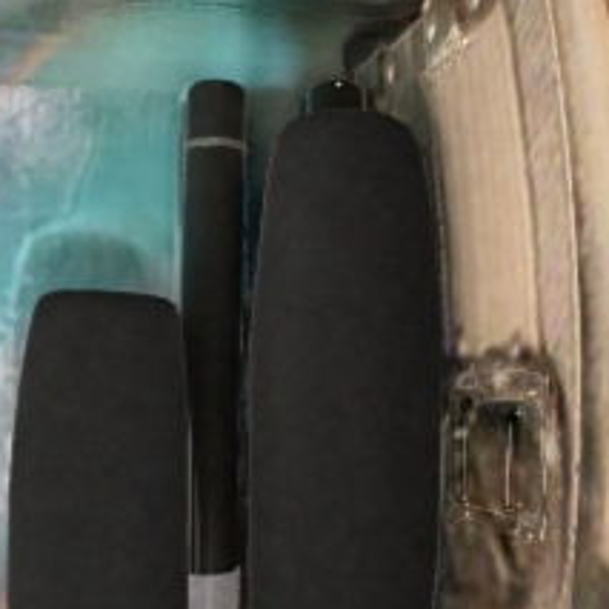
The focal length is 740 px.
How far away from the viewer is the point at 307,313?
0.192 meters

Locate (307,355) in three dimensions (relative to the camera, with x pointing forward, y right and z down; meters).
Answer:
(0.191, 0.001, 0.013)

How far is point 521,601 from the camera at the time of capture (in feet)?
0.522

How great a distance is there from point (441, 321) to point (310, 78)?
0.381 feet

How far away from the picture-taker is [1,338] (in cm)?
23.1

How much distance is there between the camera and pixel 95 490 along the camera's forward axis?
0.184 m

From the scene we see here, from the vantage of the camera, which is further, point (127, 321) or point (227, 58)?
point (227, 58)

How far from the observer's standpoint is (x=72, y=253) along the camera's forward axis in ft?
0.788

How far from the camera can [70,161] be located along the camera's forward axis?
242 mm

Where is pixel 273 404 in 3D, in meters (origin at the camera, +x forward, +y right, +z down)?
(0.195, -0.008, 0.026)

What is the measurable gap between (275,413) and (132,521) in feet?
0.158

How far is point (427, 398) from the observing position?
0.644 feet

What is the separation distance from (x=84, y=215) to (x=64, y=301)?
0.056 metres

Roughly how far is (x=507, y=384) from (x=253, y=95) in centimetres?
15.0

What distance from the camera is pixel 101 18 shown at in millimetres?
250

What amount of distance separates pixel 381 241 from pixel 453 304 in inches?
1.07

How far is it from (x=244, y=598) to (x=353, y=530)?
85mm

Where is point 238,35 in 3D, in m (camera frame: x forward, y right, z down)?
(0.264, -0.024, -0.101)

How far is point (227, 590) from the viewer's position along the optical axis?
0.225 meters
